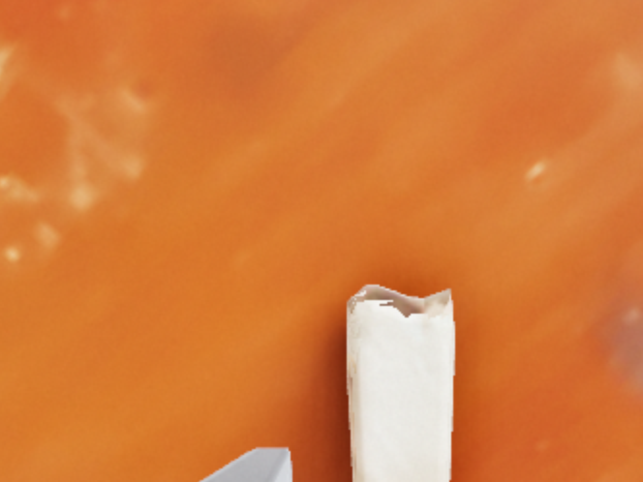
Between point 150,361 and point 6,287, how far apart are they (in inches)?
0.59

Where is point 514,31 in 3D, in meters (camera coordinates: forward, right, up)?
(0.099, 0.017, 0.018)

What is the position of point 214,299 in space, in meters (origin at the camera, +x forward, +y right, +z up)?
(0.110, -0.010, -0.006)

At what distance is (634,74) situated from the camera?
0.328 feet

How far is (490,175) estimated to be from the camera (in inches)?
4.09

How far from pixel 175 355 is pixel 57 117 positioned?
25 mm

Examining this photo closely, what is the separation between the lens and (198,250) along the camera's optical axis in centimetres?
10.8

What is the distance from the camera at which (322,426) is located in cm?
11.4

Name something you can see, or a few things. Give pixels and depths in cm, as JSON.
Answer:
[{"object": "off-white strip", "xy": [388, 442], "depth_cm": 10.7}]

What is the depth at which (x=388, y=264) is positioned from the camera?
10.7 centimetres

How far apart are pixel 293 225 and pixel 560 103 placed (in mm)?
27

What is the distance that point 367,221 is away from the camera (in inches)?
4.18

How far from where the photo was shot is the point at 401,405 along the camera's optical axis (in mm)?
106

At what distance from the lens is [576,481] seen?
0.12 m
